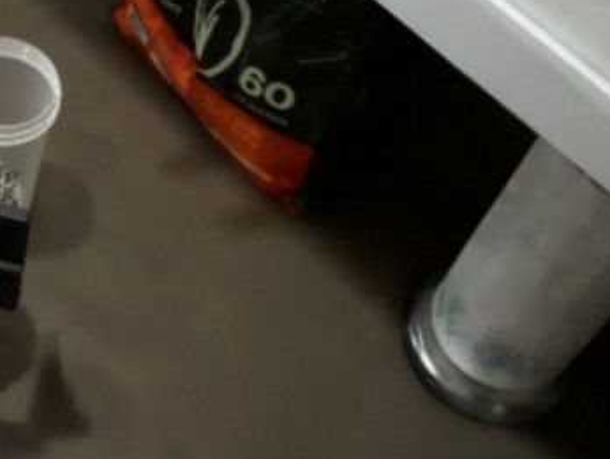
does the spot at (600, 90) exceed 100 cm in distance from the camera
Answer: No.
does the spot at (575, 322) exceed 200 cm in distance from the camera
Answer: No.
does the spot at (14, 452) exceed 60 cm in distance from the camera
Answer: Yes.
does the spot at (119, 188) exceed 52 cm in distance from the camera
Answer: Yes.
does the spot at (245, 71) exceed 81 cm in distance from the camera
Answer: Yes.
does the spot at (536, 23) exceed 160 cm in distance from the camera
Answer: No.
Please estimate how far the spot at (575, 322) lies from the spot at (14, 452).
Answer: 45.5 cm
